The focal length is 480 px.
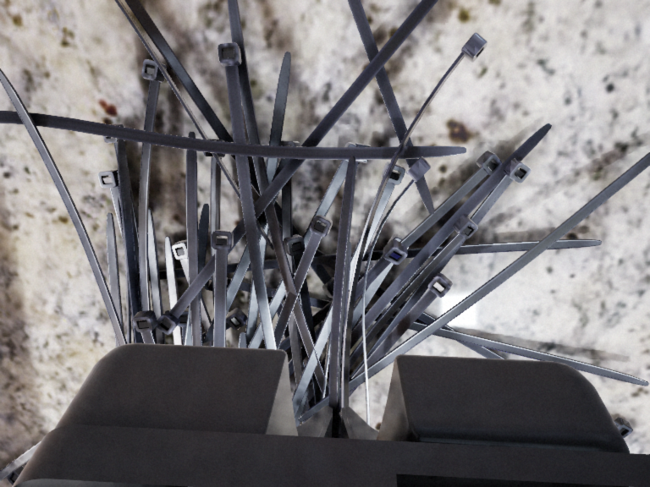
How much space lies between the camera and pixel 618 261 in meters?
0.207

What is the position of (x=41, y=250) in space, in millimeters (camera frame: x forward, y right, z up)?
(214, -126, -3)

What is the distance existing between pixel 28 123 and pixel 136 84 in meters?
0.042

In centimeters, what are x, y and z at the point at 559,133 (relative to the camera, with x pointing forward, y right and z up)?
(19.1, 9.3, 4.4)

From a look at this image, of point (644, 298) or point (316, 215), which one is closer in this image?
point (316, 215)

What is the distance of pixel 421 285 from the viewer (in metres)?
0.206

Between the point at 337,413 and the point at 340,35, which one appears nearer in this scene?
the point at 337,413

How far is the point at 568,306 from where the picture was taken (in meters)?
0.214

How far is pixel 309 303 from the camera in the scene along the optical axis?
0.203 metres

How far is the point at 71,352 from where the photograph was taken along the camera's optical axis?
23.0 cm

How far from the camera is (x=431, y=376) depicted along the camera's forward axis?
0.048 meters

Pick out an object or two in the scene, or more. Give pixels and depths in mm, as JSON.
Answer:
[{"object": "zip tie", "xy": [344, 241], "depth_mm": 138}]

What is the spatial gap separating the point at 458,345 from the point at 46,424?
0.208m

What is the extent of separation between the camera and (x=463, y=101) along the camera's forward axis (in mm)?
188

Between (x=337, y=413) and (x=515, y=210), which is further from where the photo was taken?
(x=515, y=210)

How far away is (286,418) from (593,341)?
0.209 m

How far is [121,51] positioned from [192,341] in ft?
0.391

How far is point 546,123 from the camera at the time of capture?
190mm
